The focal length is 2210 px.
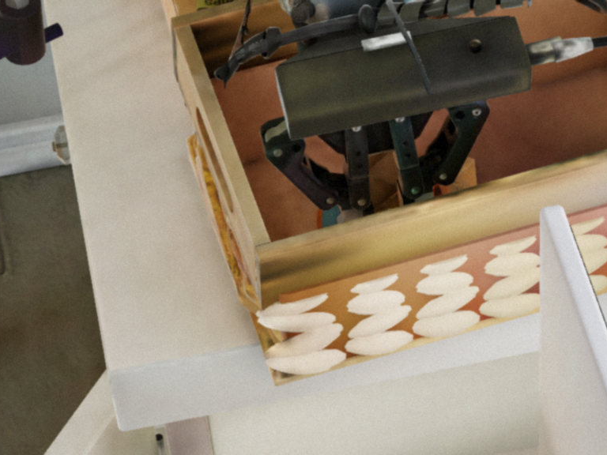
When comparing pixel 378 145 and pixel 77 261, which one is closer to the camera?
pixel 378 145

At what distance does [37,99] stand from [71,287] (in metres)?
0.260

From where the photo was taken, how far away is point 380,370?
4.526 ft

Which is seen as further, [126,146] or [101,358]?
[101,358]

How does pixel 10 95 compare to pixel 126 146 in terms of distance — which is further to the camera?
pixel 10 95

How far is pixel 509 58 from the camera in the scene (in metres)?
1.154

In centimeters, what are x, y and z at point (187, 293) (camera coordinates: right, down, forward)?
(-7.1, 4.1, 136.3)

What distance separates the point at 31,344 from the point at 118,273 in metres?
1.335

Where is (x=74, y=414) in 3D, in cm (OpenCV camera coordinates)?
(-14.9, 12.2, 144.2)

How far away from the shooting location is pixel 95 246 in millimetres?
1390

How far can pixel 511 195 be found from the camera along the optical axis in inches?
49.32

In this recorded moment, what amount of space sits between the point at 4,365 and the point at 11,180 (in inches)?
11.50

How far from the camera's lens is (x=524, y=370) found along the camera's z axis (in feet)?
4.749

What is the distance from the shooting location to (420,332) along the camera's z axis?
4.326 ft

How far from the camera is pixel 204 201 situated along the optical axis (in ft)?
4.538

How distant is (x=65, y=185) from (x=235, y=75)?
1499 millimetres

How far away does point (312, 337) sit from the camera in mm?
1290
